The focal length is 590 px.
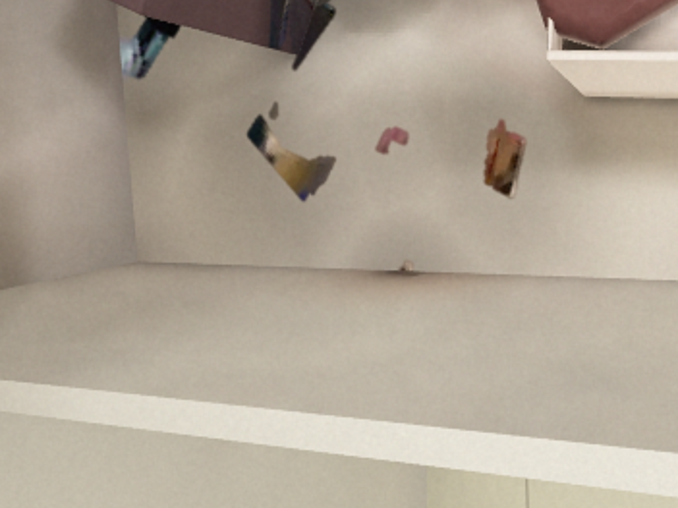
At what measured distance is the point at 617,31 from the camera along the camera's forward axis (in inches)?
12.20

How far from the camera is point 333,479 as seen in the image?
1.163 meters

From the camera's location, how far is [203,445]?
886 millimetres

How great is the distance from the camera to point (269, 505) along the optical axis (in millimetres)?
1009

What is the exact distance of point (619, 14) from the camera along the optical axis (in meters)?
0.300

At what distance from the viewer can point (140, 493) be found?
806 mm

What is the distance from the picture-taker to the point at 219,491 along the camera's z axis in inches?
36.04

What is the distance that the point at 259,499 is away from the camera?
3.245 feet
